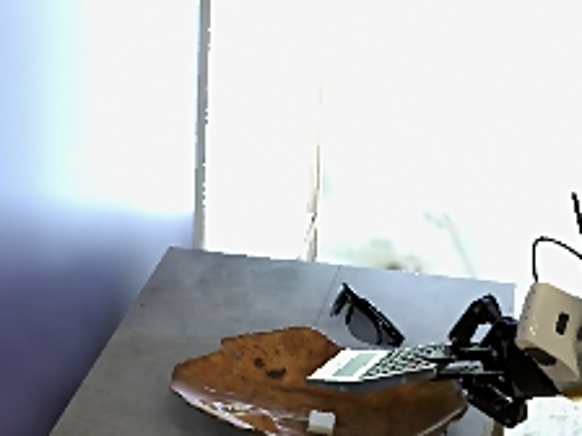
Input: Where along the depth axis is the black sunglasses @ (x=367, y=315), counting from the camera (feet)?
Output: 7.9
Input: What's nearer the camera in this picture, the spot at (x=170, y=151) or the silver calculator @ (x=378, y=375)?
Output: silver calculator @ (x=378, y=375)
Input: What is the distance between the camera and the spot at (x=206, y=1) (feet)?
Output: 9.4
